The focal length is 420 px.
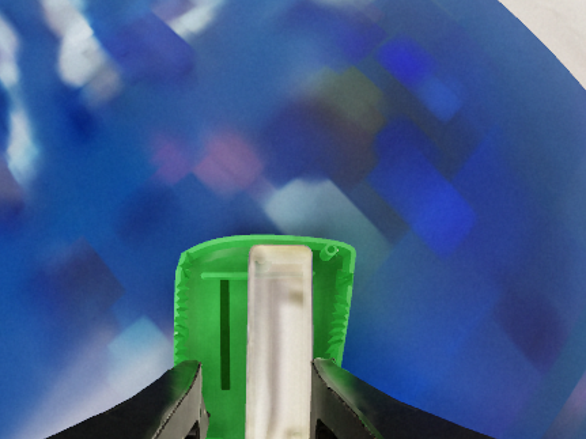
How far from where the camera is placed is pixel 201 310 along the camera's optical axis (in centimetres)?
9.6

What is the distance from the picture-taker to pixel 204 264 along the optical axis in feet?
0.325

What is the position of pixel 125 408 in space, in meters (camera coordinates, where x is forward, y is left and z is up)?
(0.050, 0.022, -0.027)

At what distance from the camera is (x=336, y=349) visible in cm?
9.2

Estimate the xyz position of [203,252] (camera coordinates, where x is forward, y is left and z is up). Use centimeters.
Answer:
(9.6, 2.1, -0.8)

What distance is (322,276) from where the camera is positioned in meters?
0.103

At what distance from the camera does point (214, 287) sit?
98 millimetres

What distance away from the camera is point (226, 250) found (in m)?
0.100

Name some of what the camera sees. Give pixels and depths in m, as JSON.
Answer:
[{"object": "translucent gas tank", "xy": [284, 307], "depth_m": 0.088}]

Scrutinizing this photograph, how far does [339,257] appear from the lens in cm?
10.4

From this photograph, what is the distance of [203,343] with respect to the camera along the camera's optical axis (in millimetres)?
94
